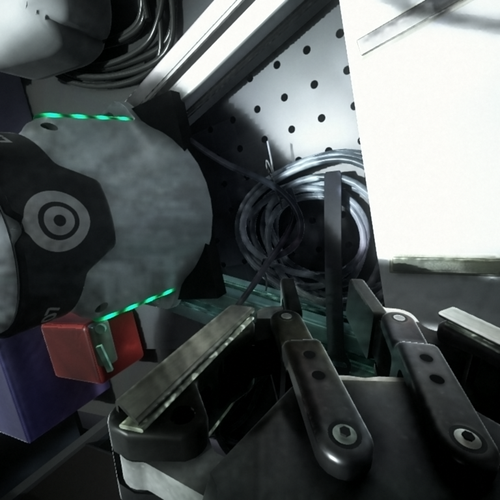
<question>Compute the x-y correction (end-effector frame, no approach) needed to point the gripper at the dark cable coil located at 110,66. Say it as you would aloud.</question>
<answer>left nineteen centimetres and up fifteen centimetres</answer>
<question>hand lined up w/ the dark flat strip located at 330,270 to within 1.3 centimetres? (Y/N)</question>
<answer>N</answer>
<question>L/R offset to the grey cable coil located at 243,228 from the tips? Say it as you would aloud.</question>
<answer>left five centimetres</answer>
